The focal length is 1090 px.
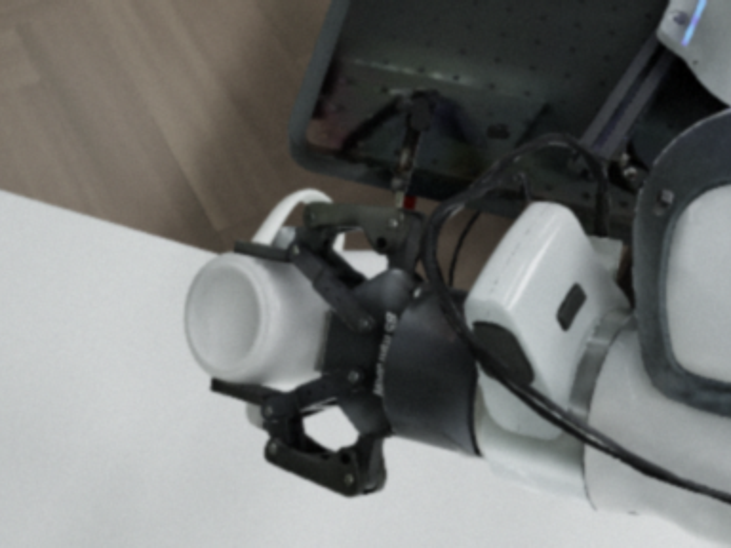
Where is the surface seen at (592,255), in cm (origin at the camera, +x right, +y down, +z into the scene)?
(9.4, -0.7, 45.1)

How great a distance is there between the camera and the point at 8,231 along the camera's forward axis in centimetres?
87.7

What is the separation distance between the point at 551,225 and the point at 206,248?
1.349 m

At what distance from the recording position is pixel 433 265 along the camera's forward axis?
1.389 feet

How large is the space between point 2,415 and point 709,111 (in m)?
0.610

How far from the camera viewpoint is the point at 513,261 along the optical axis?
0.420m

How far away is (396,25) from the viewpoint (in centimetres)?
92.8

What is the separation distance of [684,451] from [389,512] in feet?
1.300

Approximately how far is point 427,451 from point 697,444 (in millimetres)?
411

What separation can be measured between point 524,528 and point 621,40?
42.9 cm

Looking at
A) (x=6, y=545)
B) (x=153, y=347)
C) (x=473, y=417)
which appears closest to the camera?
(x=473, y=417)

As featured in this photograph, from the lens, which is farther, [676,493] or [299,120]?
[299,120]

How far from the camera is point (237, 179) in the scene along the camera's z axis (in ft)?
5.962

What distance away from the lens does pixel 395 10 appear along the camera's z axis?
3.073 feet

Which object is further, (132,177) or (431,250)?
(132,177)

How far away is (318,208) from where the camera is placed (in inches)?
21.24

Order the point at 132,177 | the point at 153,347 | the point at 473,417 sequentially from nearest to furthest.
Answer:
the point at 473,417
the point at 153,347
the point at 132,177

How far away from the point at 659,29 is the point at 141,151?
1134mm

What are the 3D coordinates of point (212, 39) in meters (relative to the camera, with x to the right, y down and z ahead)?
(-0.279, -0.429, 1.979)

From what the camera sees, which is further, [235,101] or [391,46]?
[235,101]

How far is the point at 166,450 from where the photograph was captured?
0.788 meters

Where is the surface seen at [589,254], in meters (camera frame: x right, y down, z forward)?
(0.092, -0.008, 0.449)

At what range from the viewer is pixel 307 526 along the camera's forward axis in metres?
0.765
